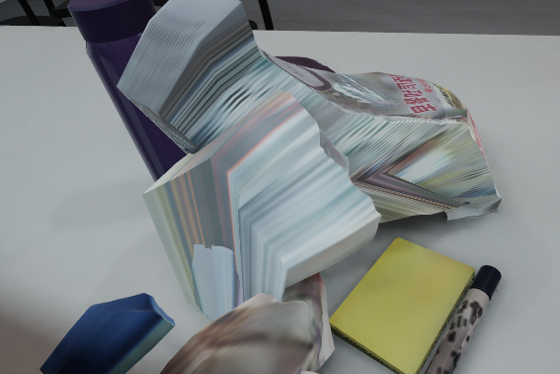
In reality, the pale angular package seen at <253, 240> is 0.09 m wide.
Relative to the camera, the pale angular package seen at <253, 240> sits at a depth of 0.23 m.
